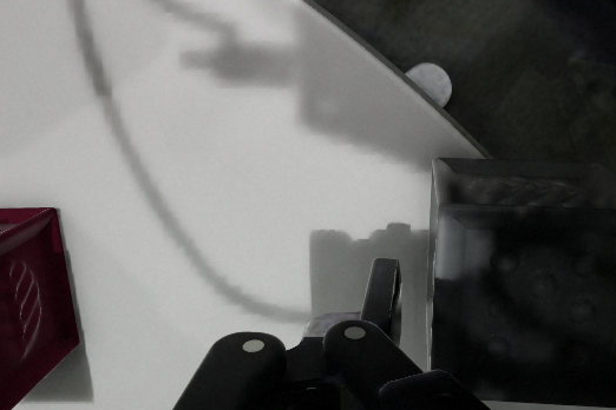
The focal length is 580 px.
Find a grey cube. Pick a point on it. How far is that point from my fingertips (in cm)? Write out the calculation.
Where the fingertips would meet: pixel (530, 281), depth ≈ 16.5 cm
Grey cube: pixel (546, 277), depth ≈ 14.5 cm
Ahead = object depth - fingertip depth = 14.5 - 16.5 = -2.0 cm
Right of the fingertips ≈ -0.1 cm
Down from the fingertips ≈ -0.5 cm
Straight-line distance = √(ahead² + right² + down²) = √((-2.0)² + (-0.1)² + (-0.5)²) = 2.1 cm
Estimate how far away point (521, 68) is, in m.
0.904
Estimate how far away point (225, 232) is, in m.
0.203
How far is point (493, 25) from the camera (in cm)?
89.2
